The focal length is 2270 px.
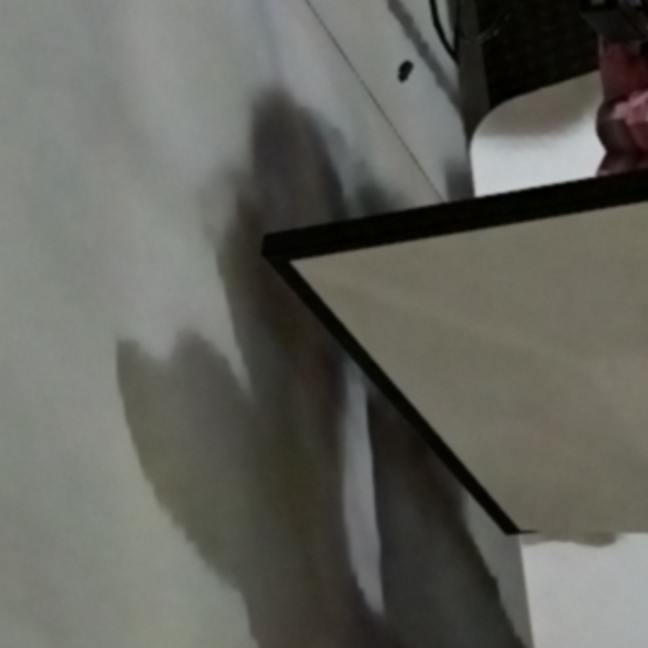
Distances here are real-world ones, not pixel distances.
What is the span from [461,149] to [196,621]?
1242 mm

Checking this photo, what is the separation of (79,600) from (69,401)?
0.449 ft

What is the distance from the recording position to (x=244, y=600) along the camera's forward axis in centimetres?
163.8

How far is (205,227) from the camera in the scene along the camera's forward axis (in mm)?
1783

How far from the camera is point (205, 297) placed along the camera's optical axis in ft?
5.704

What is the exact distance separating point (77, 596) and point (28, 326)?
17.2 centimetres

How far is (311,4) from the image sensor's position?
2.255m

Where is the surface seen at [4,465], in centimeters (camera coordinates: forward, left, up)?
(134.3, 18.8, -8.3)

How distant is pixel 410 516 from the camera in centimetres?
207.4

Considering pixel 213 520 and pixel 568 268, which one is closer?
pixel 568 268

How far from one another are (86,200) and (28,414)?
231mm

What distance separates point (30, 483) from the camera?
4.488ft

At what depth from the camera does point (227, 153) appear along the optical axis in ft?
6.178

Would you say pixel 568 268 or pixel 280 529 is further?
pixel 280 529

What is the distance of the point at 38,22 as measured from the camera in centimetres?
158.2

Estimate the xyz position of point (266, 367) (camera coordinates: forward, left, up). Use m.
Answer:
(1.822, 0.046, -0.035)

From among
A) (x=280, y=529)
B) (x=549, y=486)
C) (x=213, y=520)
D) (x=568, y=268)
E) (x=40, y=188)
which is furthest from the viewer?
(x=280, y=529)

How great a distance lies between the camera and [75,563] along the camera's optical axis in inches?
54.91

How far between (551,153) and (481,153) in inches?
2.45

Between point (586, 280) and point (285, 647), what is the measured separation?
0.649m

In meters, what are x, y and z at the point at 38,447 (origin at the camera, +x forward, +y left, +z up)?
(1.392, 0.175, -0.076)

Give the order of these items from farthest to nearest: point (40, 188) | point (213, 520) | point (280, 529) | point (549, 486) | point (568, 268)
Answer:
point (280, 529)
point (213, 520)
point (40, 188)
point (549, 486)
point (568, 268)
